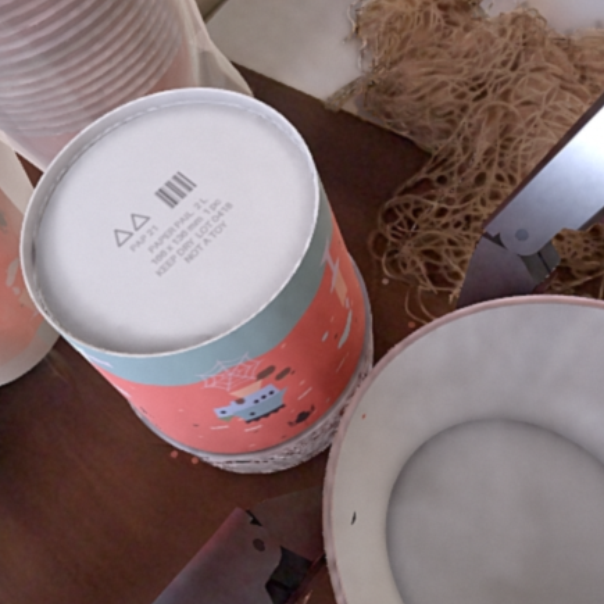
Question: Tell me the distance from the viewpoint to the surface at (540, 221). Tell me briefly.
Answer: Depth: 8.7 inches.

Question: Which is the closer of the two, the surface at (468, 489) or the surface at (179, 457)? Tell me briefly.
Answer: It's the surface at (468, 489).

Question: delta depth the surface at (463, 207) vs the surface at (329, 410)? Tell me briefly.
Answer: 3.9 inches.

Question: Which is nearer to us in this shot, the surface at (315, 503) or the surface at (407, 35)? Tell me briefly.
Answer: Should be the surface at (315, 503).

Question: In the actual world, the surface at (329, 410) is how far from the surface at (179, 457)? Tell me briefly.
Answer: I'd say 5.2 inches.

